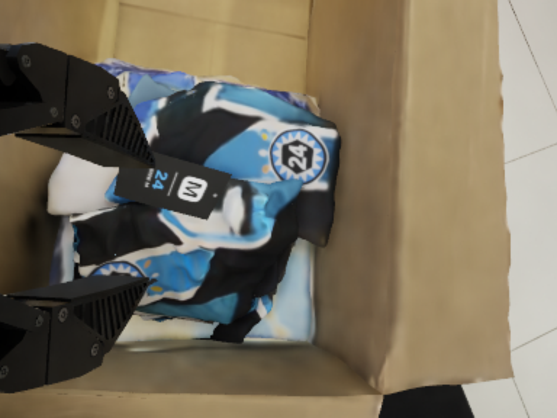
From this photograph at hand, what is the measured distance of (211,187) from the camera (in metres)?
0.404

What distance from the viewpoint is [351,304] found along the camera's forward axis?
1.238ft

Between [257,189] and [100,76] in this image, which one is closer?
[100,76]

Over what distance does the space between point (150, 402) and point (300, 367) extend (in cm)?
14.2

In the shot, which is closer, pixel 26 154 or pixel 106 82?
pixel 106 82

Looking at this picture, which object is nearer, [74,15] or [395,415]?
[74,15]

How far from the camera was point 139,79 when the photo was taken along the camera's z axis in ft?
1.577

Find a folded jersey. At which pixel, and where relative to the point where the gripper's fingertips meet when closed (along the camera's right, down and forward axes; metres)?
(205, 253), offset (0.003, 0.038, 0.196)

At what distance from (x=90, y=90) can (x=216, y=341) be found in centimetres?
36.9

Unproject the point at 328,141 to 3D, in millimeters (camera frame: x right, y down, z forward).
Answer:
(57, -77, 459)

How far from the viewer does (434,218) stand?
13.55 inches

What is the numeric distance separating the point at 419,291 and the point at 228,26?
0.504m

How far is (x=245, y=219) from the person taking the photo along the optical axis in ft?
1.265

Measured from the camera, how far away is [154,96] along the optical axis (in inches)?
18.08

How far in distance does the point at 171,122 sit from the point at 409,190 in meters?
0.253

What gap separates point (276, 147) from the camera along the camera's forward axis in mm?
429

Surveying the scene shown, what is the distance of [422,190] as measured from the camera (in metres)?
0.339

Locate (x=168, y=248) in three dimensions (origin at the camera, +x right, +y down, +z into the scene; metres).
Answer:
(-0.108, 0.039, 0.394)
